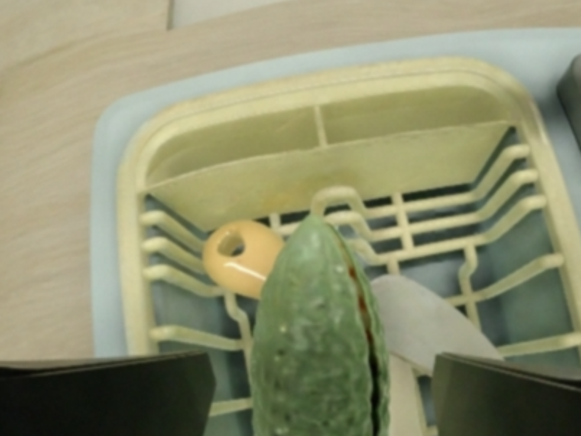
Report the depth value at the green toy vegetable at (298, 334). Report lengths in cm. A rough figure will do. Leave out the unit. 12
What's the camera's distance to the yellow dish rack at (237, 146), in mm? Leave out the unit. 169
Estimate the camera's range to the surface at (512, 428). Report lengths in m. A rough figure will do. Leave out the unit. 0.05
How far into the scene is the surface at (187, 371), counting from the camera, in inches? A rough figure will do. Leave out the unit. 4
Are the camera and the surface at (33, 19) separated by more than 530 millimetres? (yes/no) no
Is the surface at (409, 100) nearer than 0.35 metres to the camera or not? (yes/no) yes
